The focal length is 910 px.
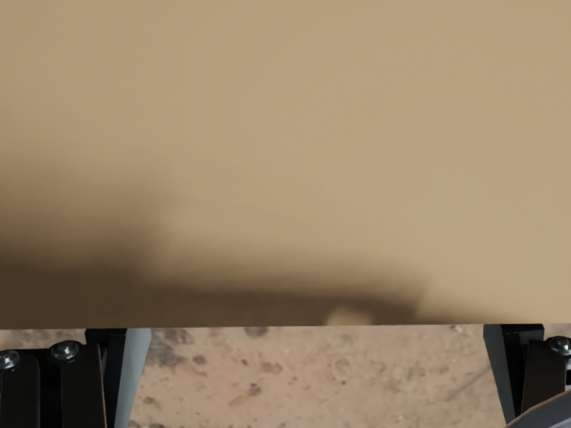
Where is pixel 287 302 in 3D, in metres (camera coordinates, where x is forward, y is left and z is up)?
(0.152, 0.000, -0.015)

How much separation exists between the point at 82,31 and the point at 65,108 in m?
0.01

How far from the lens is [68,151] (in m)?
0.13

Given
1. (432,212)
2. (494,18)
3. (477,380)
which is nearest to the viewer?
(494,18)

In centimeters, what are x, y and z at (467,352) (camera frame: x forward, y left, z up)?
(32.5, -6.6, -5.0)

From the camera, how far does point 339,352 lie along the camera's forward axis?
32.6cm

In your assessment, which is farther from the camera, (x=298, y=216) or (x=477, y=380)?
(x=477, y=380)

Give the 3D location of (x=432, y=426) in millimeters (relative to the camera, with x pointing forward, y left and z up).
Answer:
(351, -57, -83)

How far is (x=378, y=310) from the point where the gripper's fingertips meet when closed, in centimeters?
3.9

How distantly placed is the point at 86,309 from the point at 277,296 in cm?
3.2

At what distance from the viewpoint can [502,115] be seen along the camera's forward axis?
0.13 m

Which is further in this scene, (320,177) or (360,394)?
(360,394)

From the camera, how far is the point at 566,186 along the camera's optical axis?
0.14 meters

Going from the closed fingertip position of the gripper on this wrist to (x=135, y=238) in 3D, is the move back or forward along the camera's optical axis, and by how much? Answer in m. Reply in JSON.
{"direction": "back", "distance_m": 0.046}

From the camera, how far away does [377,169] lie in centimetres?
13.5

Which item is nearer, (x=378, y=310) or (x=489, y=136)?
(x=489, y=136)

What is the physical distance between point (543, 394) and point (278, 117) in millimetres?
65

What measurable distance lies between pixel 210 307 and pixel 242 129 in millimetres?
36

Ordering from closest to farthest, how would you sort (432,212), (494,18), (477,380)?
1. (494,18)
2. (432,212)
3. (477,380)

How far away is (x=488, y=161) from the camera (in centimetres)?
13.4

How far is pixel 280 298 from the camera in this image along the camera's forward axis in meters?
0.15

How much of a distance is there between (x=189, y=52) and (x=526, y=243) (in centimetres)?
6.1

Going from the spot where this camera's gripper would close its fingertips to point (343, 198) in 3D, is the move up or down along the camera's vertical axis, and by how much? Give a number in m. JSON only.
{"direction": "up", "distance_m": 0.022}

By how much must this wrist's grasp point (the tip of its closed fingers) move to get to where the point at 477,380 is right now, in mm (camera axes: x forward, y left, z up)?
(144, -65, -42)

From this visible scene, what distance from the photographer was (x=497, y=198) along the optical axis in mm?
138

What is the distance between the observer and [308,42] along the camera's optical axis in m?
0.12

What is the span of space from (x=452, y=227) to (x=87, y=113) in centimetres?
5.8
